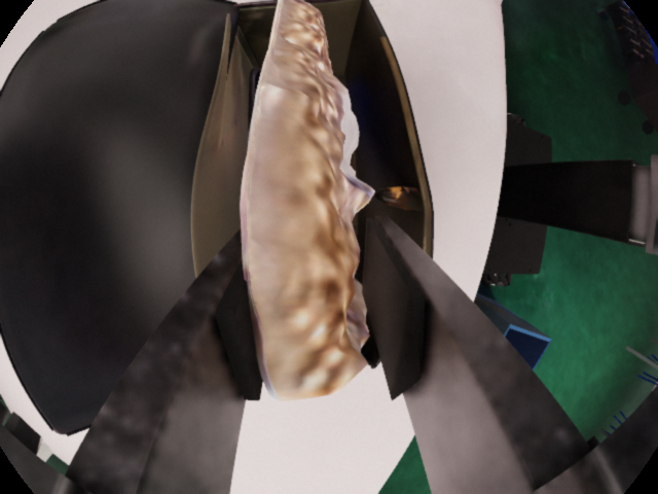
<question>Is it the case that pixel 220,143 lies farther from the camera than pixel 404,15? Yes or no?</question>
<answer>No.</answer>
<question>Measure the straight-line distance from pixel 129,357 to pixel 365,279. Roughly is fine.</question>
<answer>~13 centimetres.</answer>
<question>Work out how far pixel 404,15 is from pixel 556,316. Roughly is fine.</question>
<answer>~179 centimetres.</answer>
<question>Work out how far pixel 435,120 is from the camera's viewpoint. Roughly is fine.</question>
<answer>~24 centimetres.</answer>
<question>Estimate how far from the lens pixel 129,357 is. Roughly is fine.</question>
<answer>~11 centimetres.</answer>
